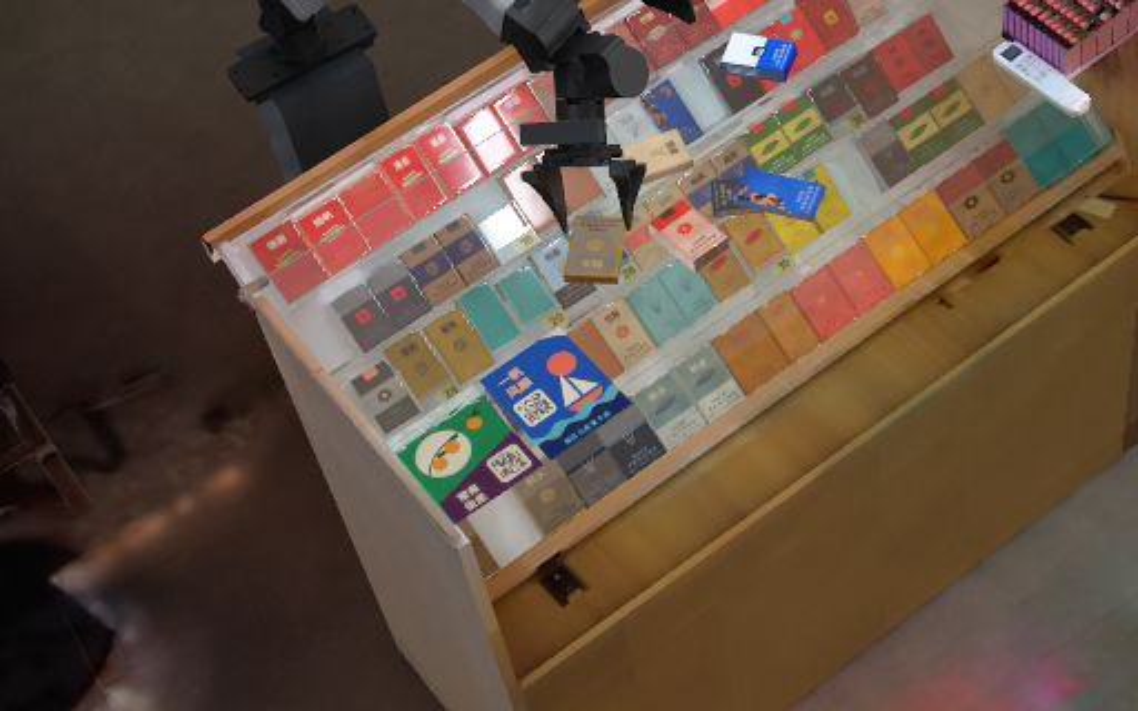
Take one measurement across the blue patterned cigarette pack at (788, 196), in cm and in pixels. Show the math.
Real span ≈ 10.2 cm
Opposite edges: (738, 185), (820, 204)
Apparent span = √((820 − 738)² + (204 − 185)²) = 84 px
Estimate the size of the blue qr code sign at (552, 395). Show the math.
Real span ≈ 11.8 cm
Opposite edges: (518, 426), (591, 360)
Apparent span = √((591 − 518)² + (426 − 360)²) = 98 px
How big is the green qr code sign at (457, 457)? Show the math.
Real span ≈ 12.1 cm
Opposite edges: (420, 484), (506, 423)
Apparent span = √((506 − 420)² + (484 − 423)²) = 105 px
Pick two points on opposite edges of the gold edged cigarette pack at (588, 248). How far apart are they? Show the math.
Real span ≈ 6.6 cm
Opposite edges: (569, 246), (621, 254)
Apparent span = √((621 − 569)² + (254 − 246)²) = 53 px
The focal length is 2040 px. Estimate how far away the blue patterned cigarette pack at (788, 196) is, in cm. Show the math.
Distance from the camera = focal length × real span ÷ apparent span = 2040 × 10.2 ÷ 84 = 247.7 cm
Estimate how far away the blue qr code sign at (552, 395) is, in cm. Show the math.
Distance from the camera = focal length × real span ÷ apparent span = 2040 × 11.8 ÷ 98 = 245.6 cm
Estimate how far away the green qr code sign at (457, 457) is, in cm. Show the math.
Distance from the camera = focal length × real span ÷ apparent span = 2040 × 12.1 ÷ 105 = 235.1 cm
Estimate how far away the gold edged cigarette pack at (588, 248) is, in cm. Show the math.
Distance from the camera = focal length × real span ÷ apparent span = 2040 × 6.6 ÷ 53 = 254.0 cm
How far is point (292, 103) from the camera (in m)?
2.689
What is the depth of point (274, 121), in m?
2.773
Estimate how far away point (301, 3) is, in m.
2.571
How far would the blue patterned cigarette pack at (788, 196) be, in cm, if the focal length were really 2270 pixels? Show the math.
Distance from the camera = focal length × real span ÷ apparent span = 2270 × 10.2 ÷ 84 = 275.6 cm
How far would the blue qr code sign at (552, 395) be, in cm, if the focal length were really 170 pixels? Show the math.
Distance from the camera = focal length × real span ÷ apparent span = 170 × 11.8 ÷ 98 = 20.5 cm
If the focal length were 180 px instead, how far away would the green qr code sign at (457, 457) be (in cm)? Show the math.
Distance from the camera = focal length × real span ÷ apparent span = 180 × 12.1 ÷ 105 = 20.7 cm
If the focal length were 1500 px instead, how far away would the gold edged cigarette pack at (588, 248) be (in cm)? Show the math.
Distance from the camera = focal length × real span ÷ apparent span = 1500 × 6.6 ÷ 53 = 186.8 cm
